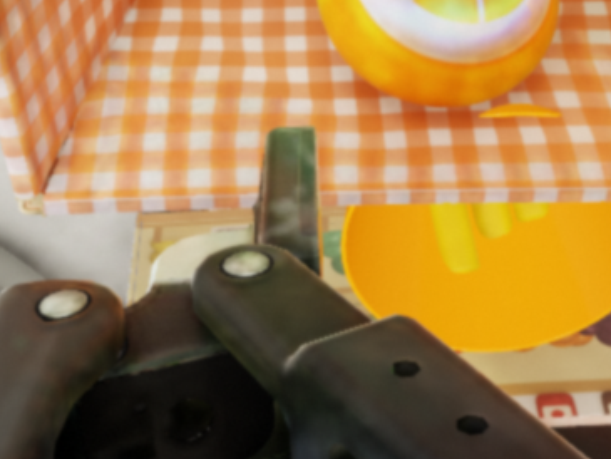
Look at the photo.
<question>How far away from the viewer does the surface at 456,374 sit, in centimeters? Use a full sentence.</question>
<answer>The camera is separated from the surface at 456,374 by 9.6 cm.</answer>
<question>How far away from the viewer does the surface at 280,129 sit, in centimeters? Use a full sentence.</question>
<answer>The camera is separated from the surface at 280,129 by 16.0 cm.</answer>
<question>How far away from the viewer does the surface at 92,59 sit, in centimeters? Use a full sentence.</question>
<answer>The camera is separated from the surface at 92,59 by 27.7 cm.</answer>
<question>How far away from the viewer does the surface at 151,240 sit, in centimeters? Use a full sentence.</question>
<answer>The camera is separated from the surface at 151,240 by 38.0 cm.</answer>
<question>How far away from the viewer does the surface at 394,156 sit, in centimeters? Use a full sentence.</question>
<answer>The camera is separated from the surface at 394,156 by 26.3 cm.</answer>
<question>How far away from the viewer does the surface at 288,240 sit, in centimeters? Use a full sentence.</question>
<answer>The camera is separated from the surface at 288,240 by 13.2 cm.</answer>
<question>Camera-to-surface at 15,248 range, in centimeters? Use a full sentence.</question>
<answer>The image puts the surface at 15,248 at a depth of 40.0 cm.</answer>
